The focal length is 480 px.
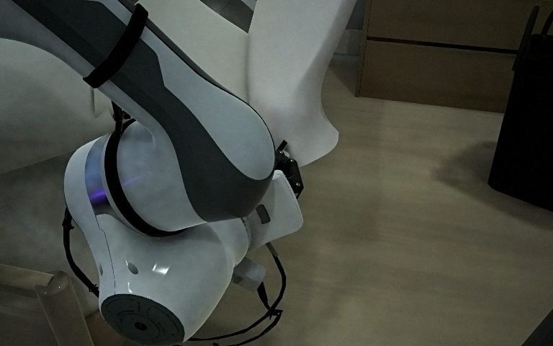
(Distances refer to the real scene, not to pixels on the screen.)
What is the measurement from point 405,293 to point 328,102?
114.1 centimetres

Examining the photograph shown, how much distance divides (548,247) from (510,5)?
39.82 inches

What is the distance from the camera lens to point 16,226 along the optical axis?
0.681 meters

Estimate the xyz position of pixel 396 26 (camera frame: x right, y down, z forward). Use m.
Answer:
(0.522, -0.638, 2.091)

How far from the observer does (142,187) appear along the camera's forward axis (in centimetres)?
34.6

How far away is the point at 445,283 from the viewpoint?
139.3 cm

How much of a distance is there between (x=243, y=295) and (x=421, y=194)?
76.9cm

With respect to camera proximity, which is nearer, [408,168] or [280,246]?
[280,246]

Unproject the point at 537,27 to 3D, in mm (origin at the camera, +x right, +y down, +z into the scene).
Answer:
(1071, -595, 1969)

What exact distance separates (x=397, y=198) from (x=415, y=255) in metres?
0.277

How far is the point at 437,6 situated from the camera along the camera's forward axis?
6.582ft

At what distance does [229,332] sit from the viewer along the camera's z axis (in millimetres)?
1249

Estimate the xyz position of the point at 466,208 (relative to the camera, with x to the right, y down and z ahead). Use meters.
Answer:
(0.659, 0.124, 1.666)

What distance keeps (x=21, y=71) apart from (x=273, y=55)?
33.4 centimetres

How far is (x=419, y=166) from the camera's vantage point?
1.868 metres

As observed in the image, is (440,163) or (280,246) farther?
(440,163)

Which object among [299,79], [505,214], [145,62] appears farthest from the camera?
[505,214]

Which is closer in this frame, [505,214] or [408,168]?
[505,214]

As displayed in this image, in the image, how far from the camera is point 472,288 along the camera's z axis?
1.380 m

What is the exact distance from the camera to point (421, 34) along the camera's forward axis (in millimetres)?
2087

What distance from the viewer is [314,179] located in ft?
5.872

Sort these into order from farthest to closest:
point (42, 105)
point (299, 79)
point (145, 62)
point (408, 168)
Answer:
point (408, 168) → point (299, 79) → point (42, 105) → point (145, 62)

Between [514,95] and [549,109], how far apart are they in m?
0.114
